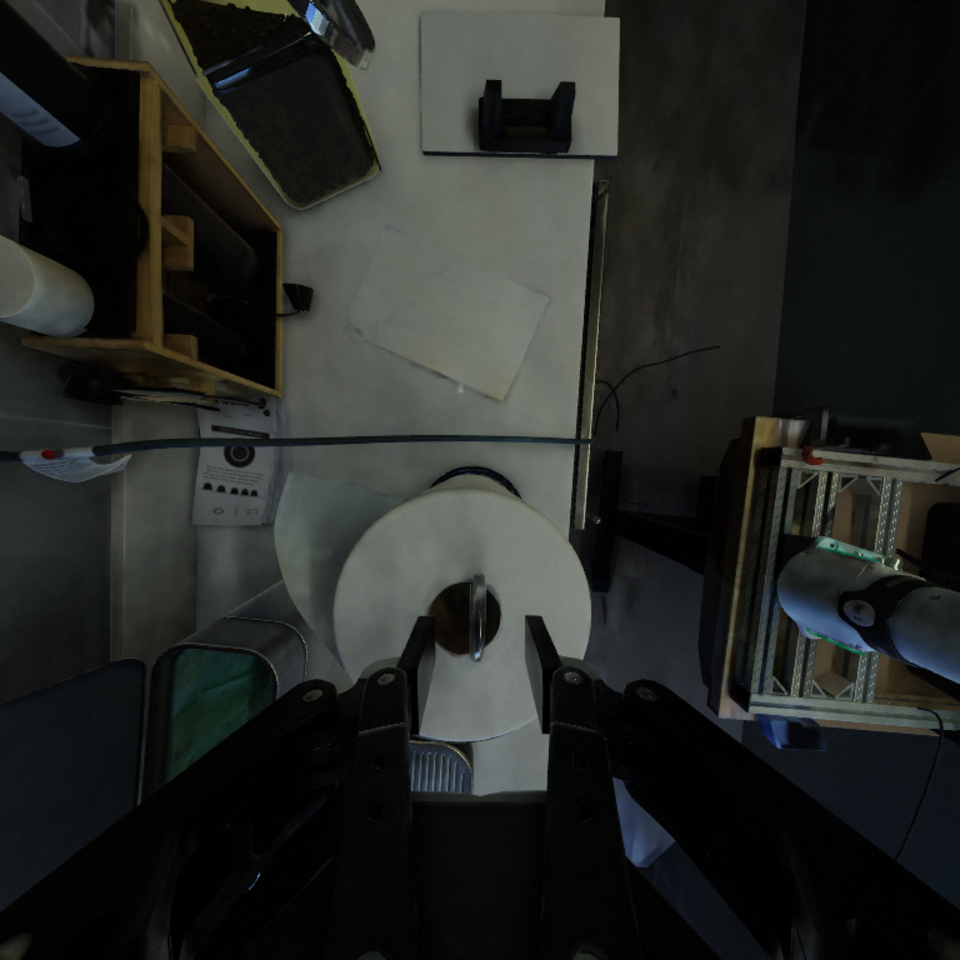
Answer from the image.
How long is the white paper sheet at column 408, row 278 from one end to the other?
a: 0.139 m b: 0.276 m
b: 0.276 m
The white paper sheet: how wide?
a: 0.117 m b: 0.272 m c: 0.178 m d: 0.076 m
c: 0.178 m
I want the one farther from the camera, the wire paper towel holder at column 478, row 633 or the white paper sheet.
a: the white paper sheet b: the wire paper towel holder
a: the white paper sheet
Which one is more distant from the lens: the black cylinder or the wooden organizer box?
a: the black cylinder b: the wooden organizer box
b: the wooden organizer box
